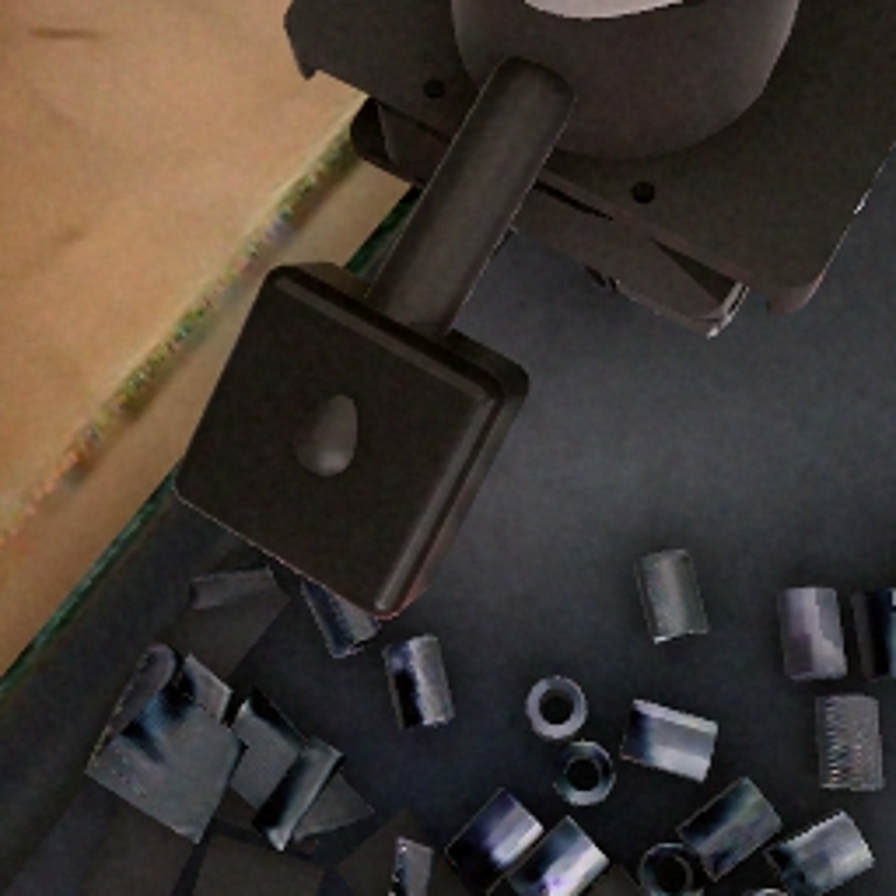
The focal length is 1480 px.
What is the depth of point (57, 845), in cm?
33.7
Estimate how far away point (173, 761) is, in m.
0.327
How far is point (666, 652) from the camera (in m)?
0.336
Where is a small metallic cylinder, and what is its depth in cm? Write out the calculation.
Location: (421, 680)
Edge pixels: (408, 641), (428, 727)
Size in the image = √((428 - 408)² + (727 - 641)²) = 88 px
Real size ≈ 1.9 cm
Depth = focal length · real size / size in the image = 1480 · 1.9 / 88 = 32.0 cm
